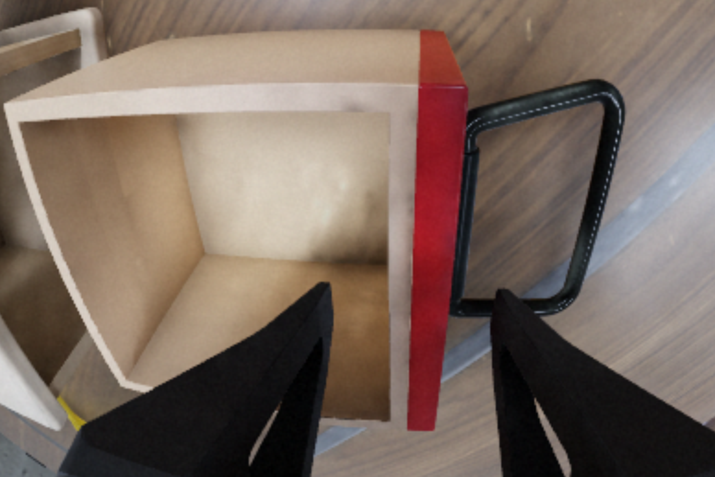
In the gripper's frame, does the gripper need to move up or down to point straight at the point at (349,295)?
Down
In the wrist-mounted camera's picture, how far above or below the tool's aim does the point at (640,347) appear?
Down: 120 millimeters
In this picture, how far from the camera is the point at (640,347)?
Approx. 237 millimeters
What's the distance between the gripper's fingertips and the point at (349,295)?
Approx. 78 millimeters
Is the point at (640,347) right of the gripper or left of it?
Right
